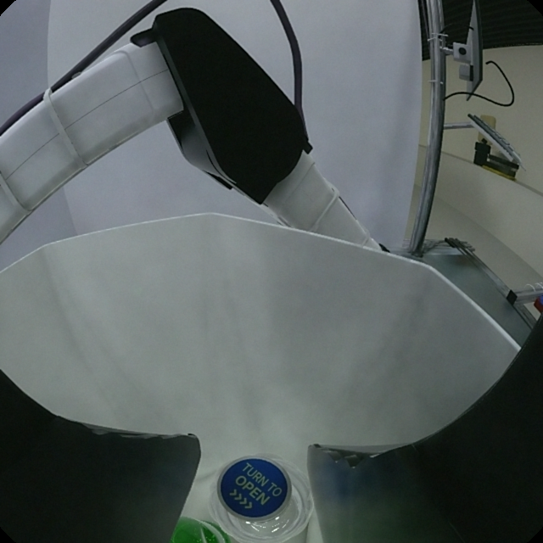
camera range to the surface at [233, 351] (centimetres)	13.8
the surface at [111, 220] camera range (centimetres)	64.5
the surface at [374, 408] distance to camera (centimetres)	9.5
